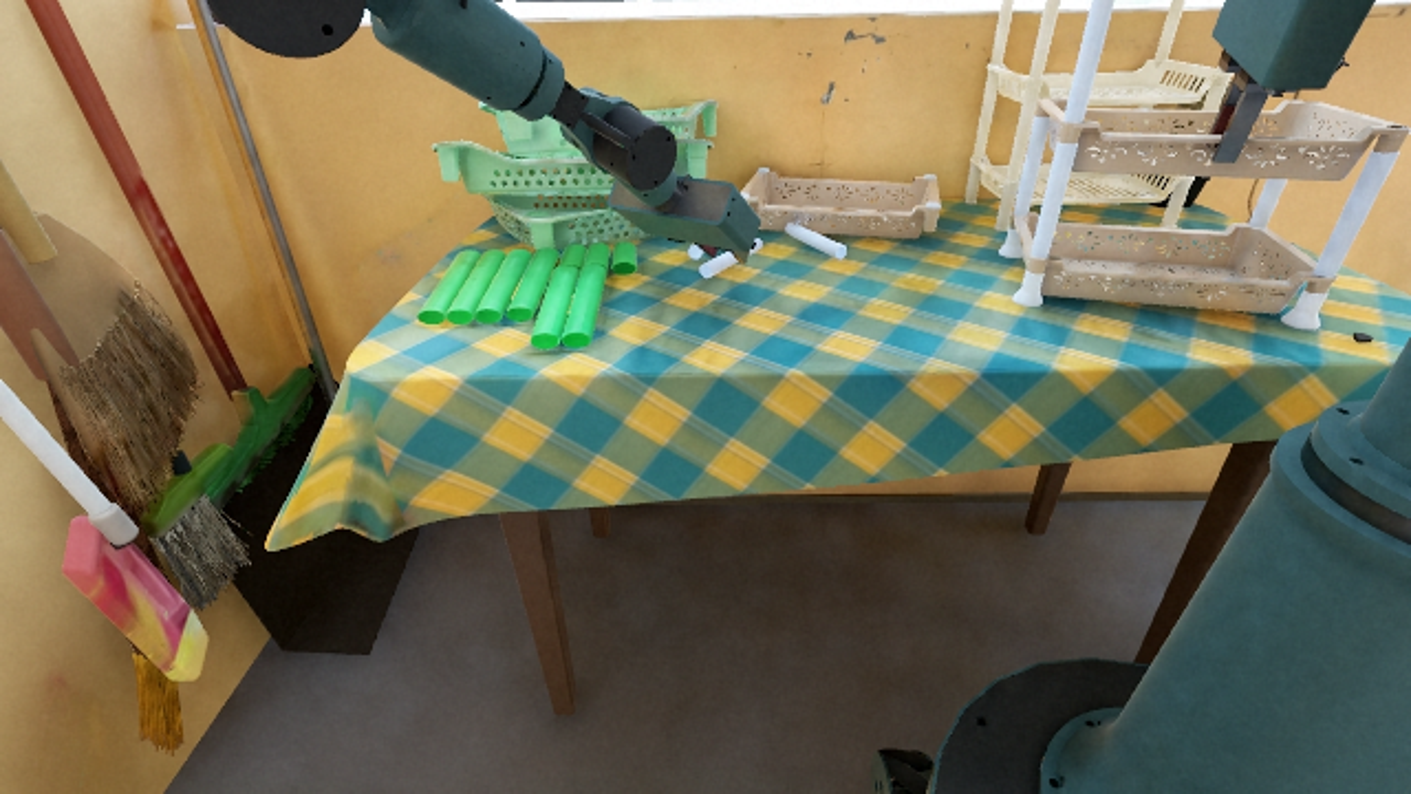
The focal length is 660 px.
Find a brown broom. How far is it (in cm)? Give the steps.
Position in the image: (84, 281)
Edge pixels: (35, 355), (152, 295)
Size in pixels = √((152 - 35)² + (355 - 295)²) = 131 px
True size ≈ 15.5 cm
Distance from the camera = focal length × true size / size in pixels = 660 × 15.5 / 131 = 78.1 cm
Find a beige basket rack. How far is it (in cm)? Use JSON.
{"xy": [1293, 151], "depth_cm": 59.7}
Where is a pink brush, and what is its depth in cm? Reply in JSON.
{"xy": [98, 567], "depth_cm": 69.6}
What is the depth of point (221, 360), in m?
0.98
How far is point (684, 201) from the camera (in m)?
0.68
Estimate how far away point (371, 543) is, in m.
1.33
